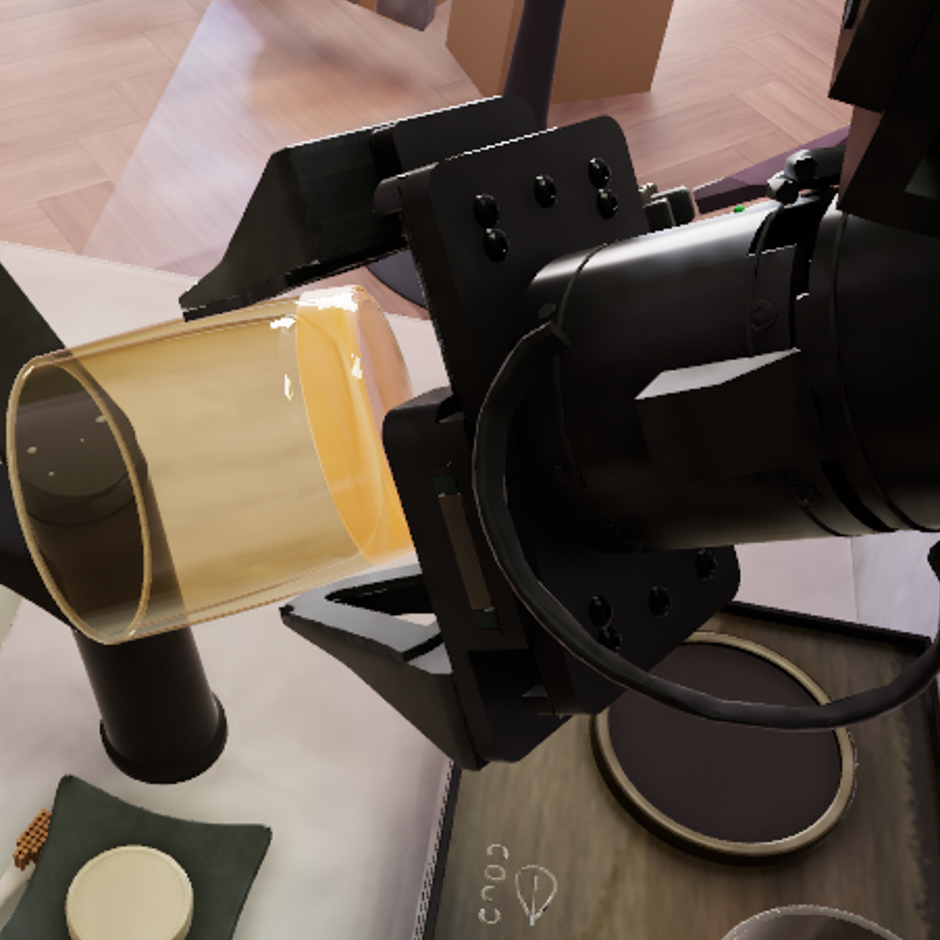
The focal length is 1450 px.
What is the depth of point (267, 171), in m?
0.26
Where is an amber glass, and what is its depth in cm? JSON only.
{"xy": [146, 439], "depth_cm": 30.9}
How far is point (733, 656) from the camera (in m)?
0.53
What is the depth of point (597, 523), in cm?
25.3
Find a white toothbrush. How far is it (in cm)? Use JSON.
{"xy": [28, 837], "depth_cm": 53.8}
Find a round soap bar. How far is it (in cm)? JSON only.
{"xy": [150, 891], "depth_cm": 52.1}
